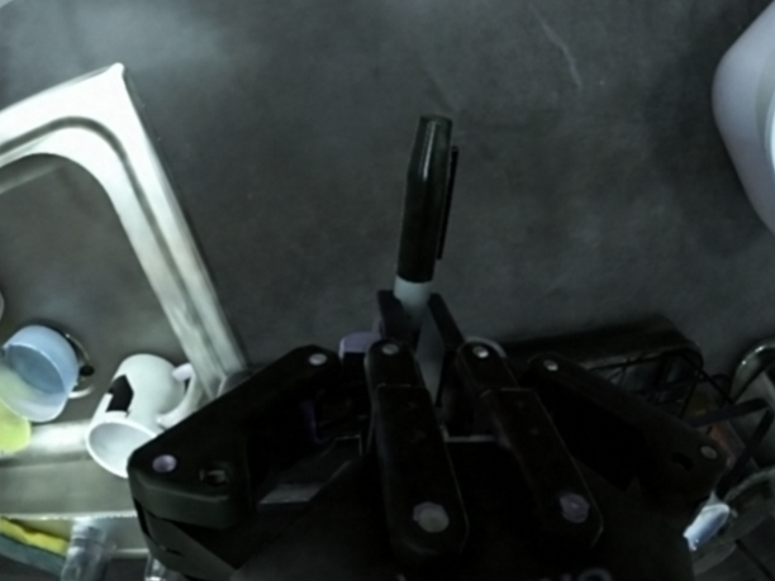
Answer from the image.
Along the gripper's pointing direction, the light grey plastic container at column 749, row 87 lies ahead of the fingertips by 6.6 centimeters.
In this image, the light grey plastic container at column 749, row 87 sits on the gripper's right.
